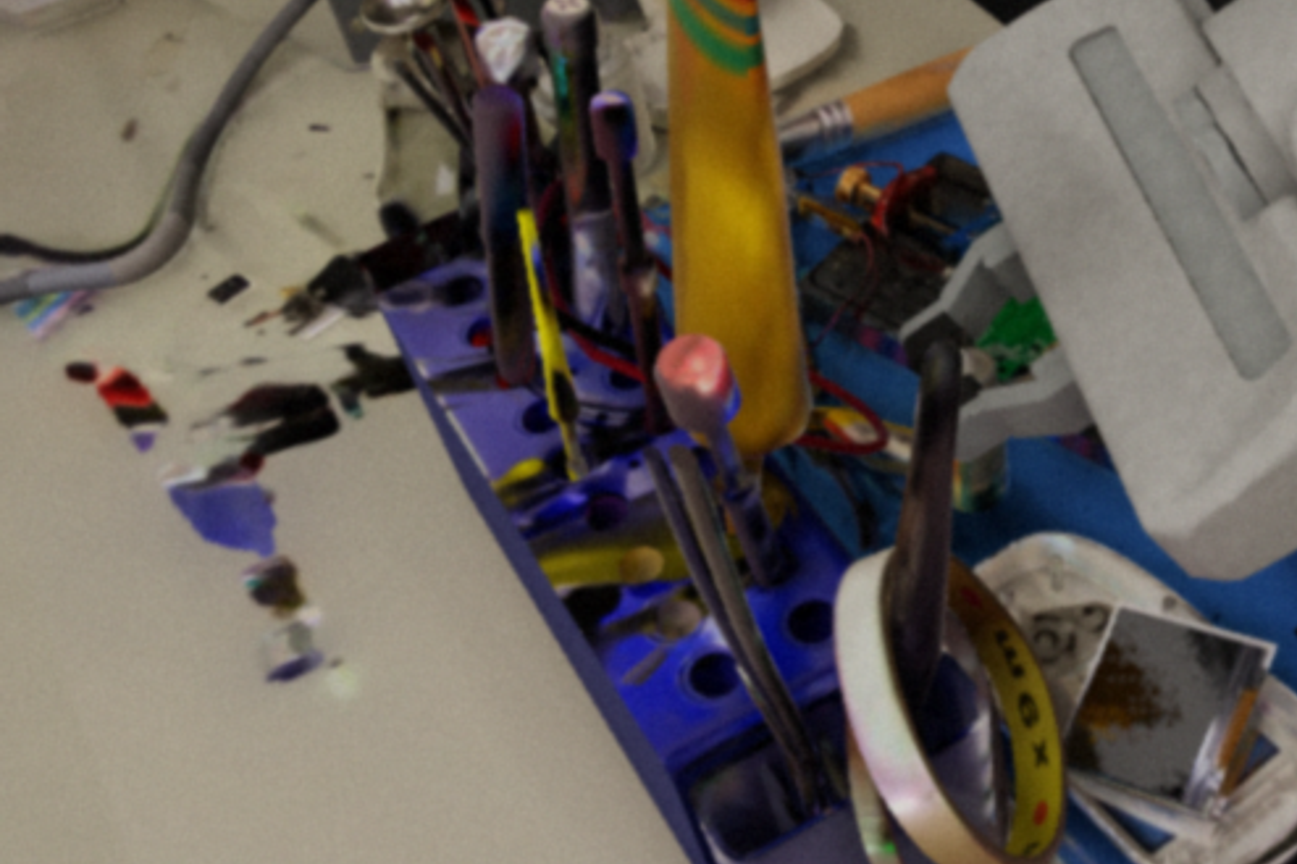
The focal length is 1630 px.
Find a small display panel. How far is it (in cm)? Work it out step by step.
Location: (1182, 718)
Endpoints: (1128, 794), (1197, 622)
Size in the image = √((1197 − 1128)² + (794 − 622)²) = 185 px
True size ≈ 5.7 cm
Depth = focal length × true size ÷ size in the image = 1630 × 5.7 ÷ 185 = 50.2 cm
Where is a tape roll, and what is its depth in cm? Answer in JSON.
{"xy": [867, 649], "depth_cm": 38.6}
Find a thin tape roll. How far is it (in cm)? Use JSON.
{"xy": [888, 852], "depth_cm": 39.1}
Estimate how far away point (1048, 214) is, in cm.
46.8
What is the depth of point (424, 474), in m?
0.599
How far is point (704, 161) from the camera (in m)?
0.369
